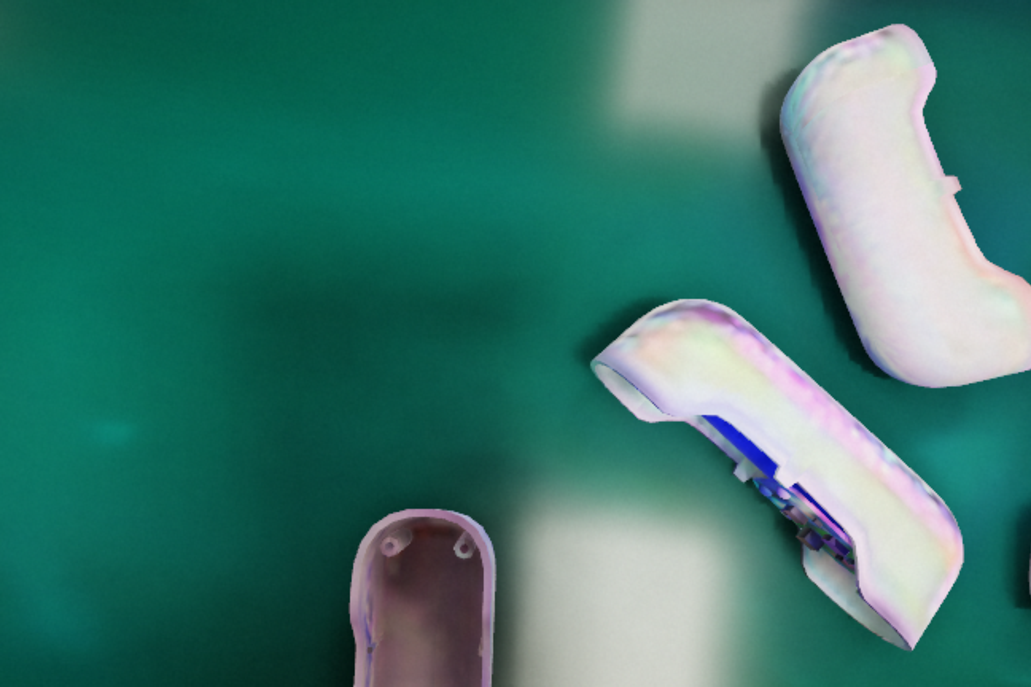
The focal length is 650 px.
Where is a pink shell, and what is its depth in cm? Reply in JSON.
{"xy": [446, 613], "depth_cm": 15.2}
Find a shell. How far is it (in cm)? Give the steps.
Location: (883, 164)
Edge pixels: (829, 47), (976, 381)
Apparent size = √((976 - 829)² + (381 - 47)²) = 365 px
Physical size ≈ 8.6 cm
Distance from the camera = focal length × physical size / apparent size = 650 × 8.6 / 365 = 15.3 cm
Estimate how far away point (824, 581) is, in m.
0.158
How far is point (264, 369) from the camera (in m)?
0.162
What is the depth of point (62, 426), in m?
0.157
